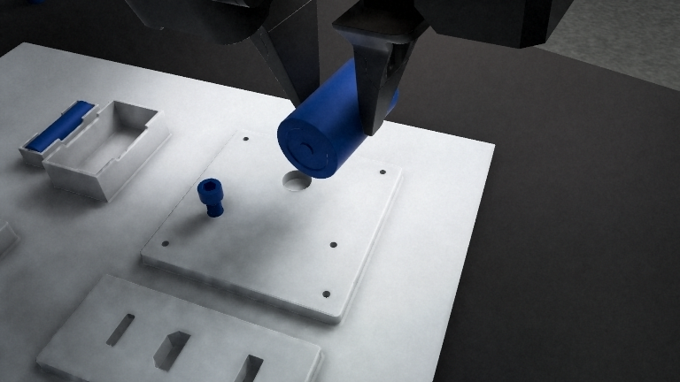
Query: How far off is the point at 179,291 from whoever took this picture? No need to be exact.
Result: 27 centimetres
Query: Need depth of the blue small fastener located at 209,195 from the camera. No need to be exact.
Result: 28 centimetres
Query: Quick one: depth of the blue thin rod located at 57,129? No need to be exact.
Result: 34 centimetres
Query: Which is further into the scene, the point at 459,114 or the blue thick cylinder located at 336,129?
Result: The point at 459,114
Query: Is the point at 335,271 or the point at 418,126 the nearer one?
Result: The point at 335,271
